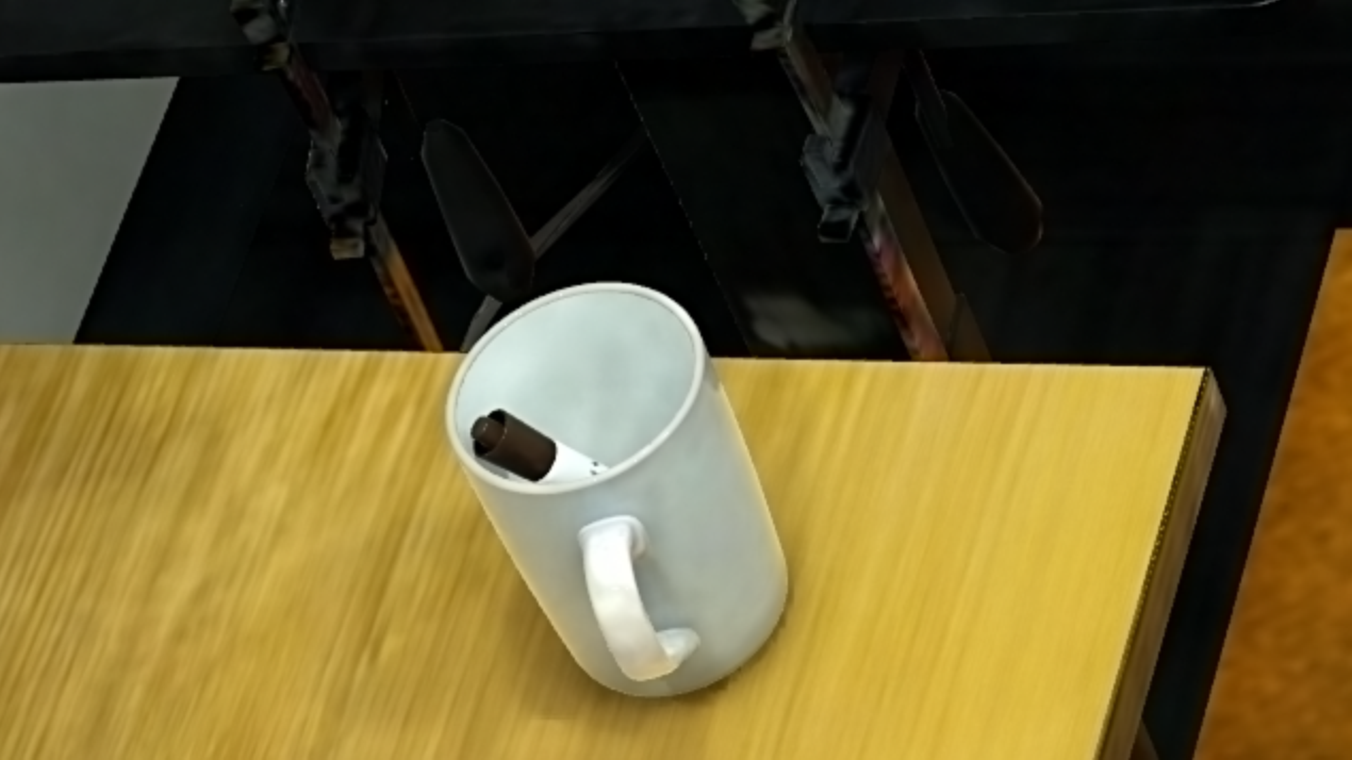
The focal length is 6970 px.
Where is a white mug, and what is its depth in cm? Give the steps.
Pixel: (673, 522)
Opposite edges: (531, 302), (720, 679)
Size in pixels = sqrt((720 - 531)^2 + (679 - 302)^2) = 422 px
Real size ≈ 14.3 cm
Distance from the camera = focal length * real size / size in pixels = 6970 * 14.3 / 422 = 236.2 cm
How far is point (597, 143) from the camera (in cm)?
371.3
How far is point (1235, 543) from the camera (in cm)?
339.4
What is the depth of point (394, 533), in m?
2.458
